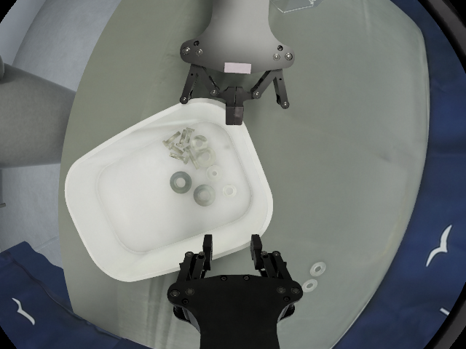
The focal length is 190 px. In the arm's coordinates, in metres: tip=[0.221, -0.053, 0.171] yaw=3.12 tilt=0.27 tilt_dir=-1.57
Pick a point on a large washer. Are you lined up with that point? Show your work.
Large washer: at (175, 186)
Where the gripper would land: (229, 218)
Error right in the picture ~ -0.071 m
Error up in the picture ~ 0.041 m
Picture right, in the arm's axes = (cos(yaw), sin(yaw)) = (cos(3.12), sin(3.12)) = (-1.000, 0.022)
Picture up, in the arm's axes = (-sin(yaw), cos(yaw)) = (-0.022, -1.000)
Move = error right * picture right + error up * picture up = -0.071 * (-1.000, 0.022) + 0.041 * (-0.022, -1.000) = (0.070, -0.043) m
Goal = tip + move = (0.221, -0.053) + (0.070, -0.043) = (0.291, -0.096) m
Distance to move = sqrt(0.070**2 + (-0.043)**2) = 0.082 m
Lined up (within 0.02 m)? 0.082 >= 0.02, so no
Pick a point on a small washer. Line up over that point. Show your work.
Small washer: at (209, 175)
Where the gripper would land: (229, 218)
Error right in the picture ~ -0.027 m
Error up in the picture ~ 0.056 m
Picture right, in the arm's axes = (cos(yaw), sin(yaw)) = (cos(3.12), sin(3.12)) = (-1.000, 0.022)
Picture up, in the arm's axes = (-sin(yaw), cos(yaw)) = (-0.022, -1.000)
Move = error right * picture right + error up * picture up = -0.027 * (-1.000, 0.022) + 0.056 * (-0.022, -1.000) = (0.026, -0.057) m
Goal = tip + move = (0.221, -0.053) + (0.026, -0.057) = (0.247, -0.110) m
Distance to move = sqrt(0.026**2 + (-0.057)**2) = 0.063 m
Lined up before the move (within 0.02 m)? 0.063 >= 0.02, so no
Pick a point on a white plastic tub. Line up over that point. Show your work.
White plastic tub: at (129, 231)
Where the gripper would land: (229, 218)
Error right in the picture ~ -0.148 m
Error up in the picture ~ -0.029 m
Picture right, in the arm's axes = (cos(yaw), sin(yaw)) = (cos(3.12), sin(3.12)) = (-1.000, 0.022)
Picture up, in the arm's axes = (-sin(yaw), cos(yaw)) = (-0.022, -1.000)
Move = error right * picture right + error up * picture up = -0.148 * (-1.000, 0.022) + (-0.029) * (-0.022, -1.000) = (0.149, 0.026) m
Goal = tip + move = (0.221, -0.053) + (0.149, 0.026) = (0.370, -0.027) m
Distance to move = sqrt(0.149**2 + 0.026**2) = 0.151 m
Lined up before the move (within 0.02 m)? 0.151 >= 0.02, so no
